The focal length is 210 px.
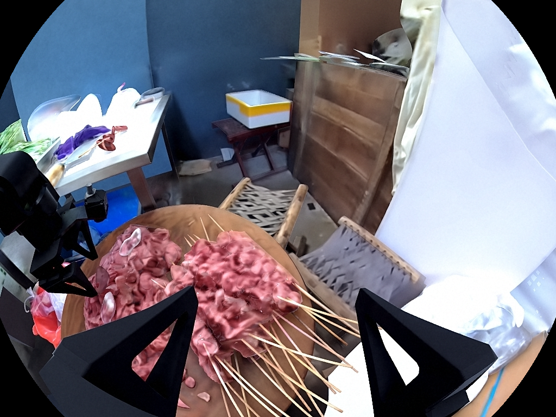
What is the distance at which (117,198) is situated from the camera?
737mm

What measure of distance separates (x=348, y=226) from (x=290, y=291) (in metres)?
0.351

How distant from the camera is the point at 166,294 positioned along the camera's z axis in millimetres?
233

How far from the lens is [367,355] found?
0.078 m

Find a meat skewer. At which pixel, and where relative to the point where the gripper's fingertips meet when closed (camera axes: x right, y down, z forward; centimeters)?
[204, 346], offset (-8.3, 10.8, 8.4)

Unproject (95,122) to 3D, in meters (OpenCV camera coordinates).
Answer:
(-0.698, -0.328, 0.519)

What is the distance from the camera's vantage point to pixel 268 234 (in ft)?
1.251

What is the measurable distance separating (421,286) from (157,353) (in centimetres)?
56.6

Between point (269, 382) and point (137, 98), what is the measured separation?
1.001 meters

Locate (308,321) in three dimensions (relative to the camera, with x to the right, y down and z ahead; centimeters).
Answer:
(4.4, 16.2, 26.1)

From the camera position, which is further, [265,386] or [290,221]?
[290,221]

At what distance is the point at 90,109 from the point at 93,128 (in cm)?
17.1

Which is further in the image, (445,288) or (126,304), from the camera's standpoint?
(445,288)

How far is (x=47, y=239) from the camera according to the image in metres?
0.122

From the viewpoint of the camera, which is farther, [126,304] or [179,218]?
[179,218]

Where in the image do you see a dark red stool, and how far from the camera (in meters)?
[235, 134], 0.903 meters

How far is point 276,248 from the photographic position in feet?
1.174

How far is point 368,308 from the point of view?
0.085 metres

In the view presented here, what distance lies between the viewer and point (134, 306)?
0.756ft
